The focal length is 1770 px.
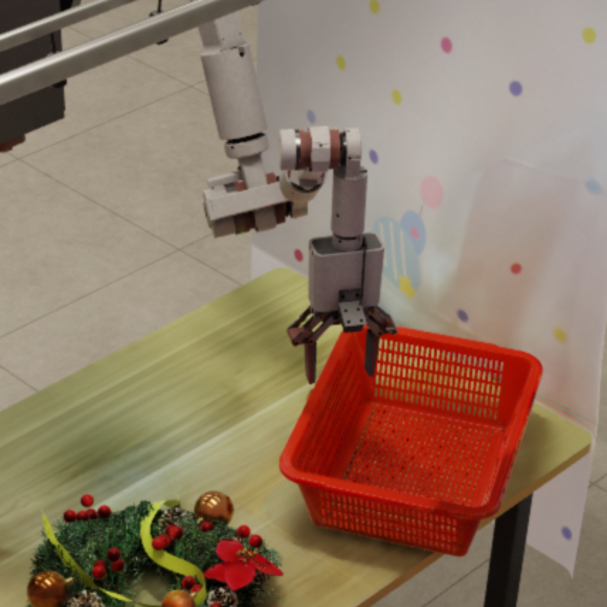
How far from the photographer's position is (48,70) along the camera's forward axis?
1.273 metres

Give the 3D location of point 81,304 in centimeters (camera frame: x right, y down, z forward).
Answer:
(-49.9, 0.1, 397.0)

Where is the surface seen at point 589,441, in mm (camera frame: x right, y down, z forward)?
(385, 187, 2396)

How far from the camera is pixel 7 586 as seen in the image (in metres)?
2.112

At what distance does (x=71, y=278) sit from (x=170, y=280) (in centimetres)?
22.8

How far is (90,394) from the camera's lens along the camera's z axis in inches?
96.20

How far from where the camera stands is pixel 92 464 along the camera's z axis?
231.5 centimetres

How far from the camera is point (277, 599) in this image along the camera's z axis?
6.929 ft

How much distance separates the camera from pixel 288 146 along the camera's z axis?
2.024 metres

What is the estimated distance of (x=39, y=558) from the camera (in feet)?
6.824

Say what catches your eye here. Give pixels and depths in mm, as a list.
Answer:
- red plastic basket [321,481]: 2129 mm

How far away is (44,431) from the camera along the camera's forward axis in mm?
2370

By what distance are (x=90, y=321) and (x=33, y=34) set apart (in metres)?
2.606
